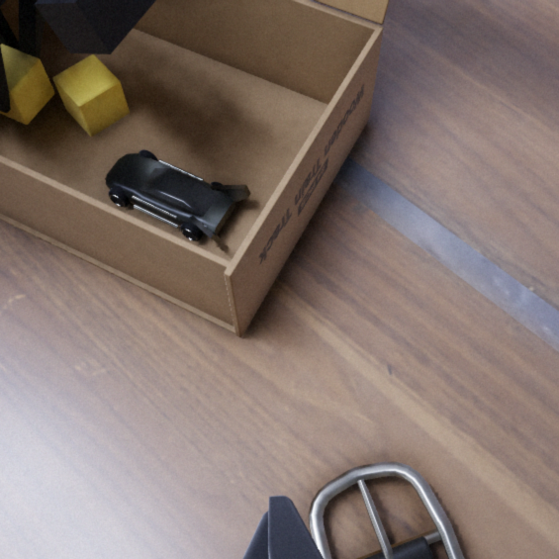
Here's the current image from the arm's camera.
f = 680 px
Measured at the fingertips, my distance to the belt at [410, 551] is 0.180 meters.
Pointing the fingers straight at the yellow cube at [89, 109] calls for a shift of 0.093 meters left and 0.022 meters up.
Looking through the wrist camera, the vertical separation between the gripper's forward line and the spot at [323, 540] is 0.122 meters down.
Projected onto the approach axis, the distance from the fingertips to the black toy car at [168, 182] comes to 0.244 meters.
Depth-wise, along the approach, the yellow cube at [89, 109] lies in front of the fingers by 0.280 meters.
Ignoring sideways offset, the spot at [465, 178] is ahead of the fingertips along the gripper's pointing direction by 0.266 meters.
